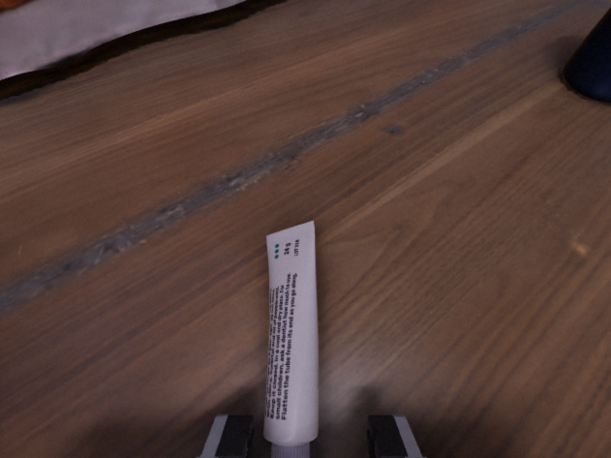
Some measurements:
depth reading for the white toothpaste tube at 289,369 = 11 cm
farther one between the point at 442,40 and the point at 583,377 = the point at 442,40
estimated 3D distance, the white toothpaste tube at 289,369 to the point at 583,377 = 16 cm
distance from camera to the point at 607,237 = 17 cm
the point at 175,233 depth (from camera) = 17 cm
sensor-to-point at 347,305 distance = 15 cm
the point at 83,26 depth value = 22 cm
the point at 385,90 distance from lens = 24 cm
